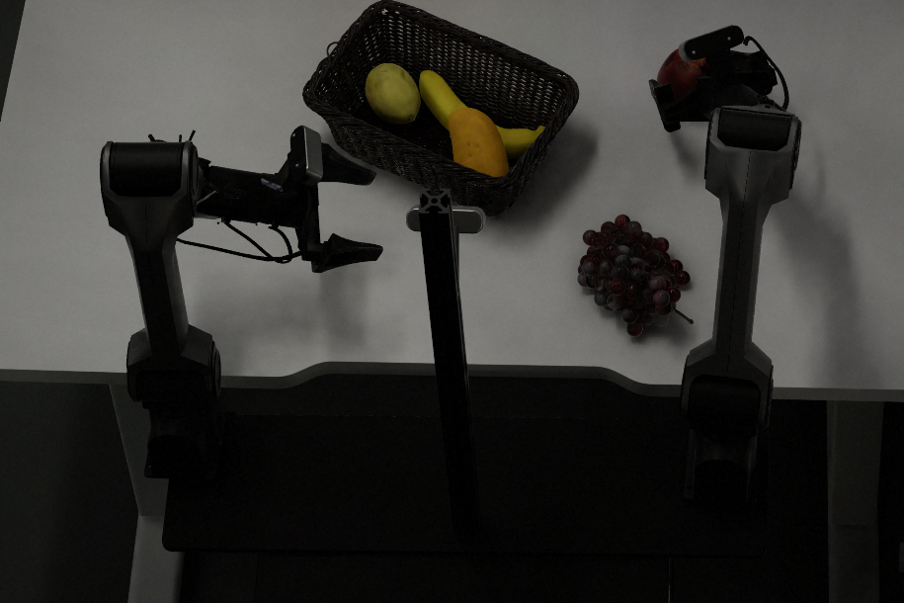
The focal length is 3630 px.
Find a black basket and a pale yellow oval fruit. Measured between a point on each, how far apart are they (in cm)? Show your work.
Black basket: at (433, 166), depth ≈ 421.7 cm
Pale yellow oval fruit: at (385, 93), depth ≈ 432.0 cm
Gap in the image plane ≈ 10.6 cm
Depth gap = 432.0 - 421.7 = 10.3 cm
Distance = sqrt(gap in the image plane^2 + depth gap^2) = sqrt(10.6^2 + 10.3^2) = 14.8 cm
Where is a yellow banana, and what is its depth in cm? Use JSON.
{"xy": [436, 99], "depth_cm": 434.0}
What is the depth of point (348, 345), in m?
4.181
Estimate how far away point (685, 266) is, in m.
4.226
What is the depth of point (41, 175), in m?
4.351
